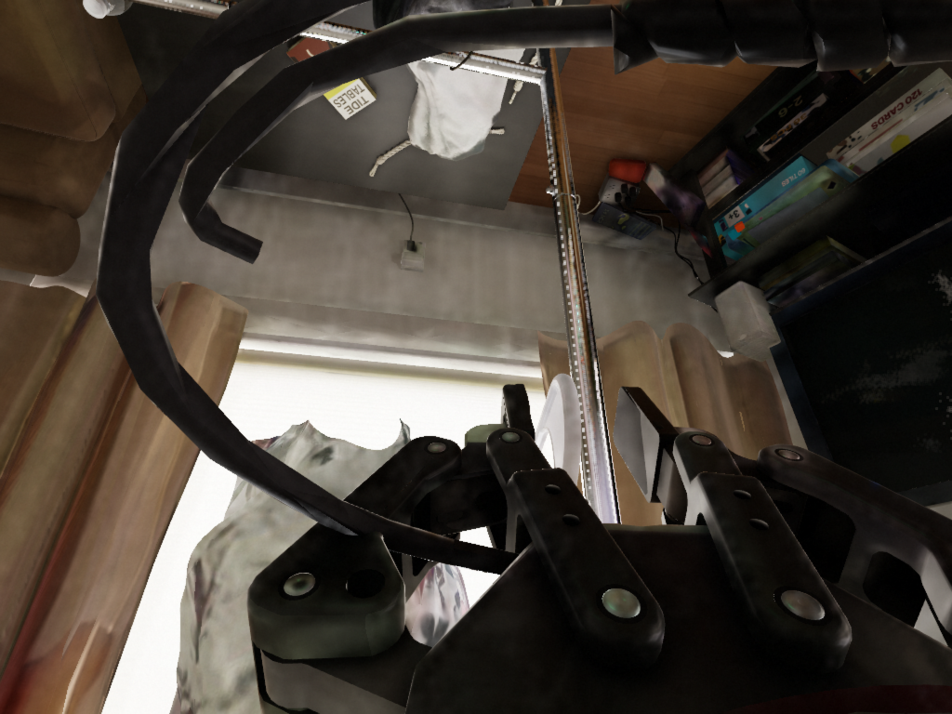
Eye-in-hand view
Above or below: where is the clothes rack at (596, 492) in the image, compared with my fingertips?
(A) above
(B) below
(B)
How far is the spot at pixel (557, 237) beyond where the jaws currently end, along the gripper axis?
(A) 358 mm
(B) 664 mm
(A)
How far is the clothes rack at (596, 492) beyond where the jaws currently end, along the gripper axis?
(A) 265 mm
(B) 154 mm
(B)
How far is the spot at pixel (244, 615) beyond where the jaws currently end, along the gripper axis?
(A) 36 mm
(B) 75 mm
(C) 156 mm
(A)
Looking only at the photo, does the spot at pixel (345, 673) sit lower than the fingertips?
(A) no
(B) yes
(B)
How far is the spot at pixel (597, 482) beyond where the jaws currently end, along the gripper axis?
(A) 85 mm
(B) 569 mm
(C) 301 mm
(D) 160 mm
(D)
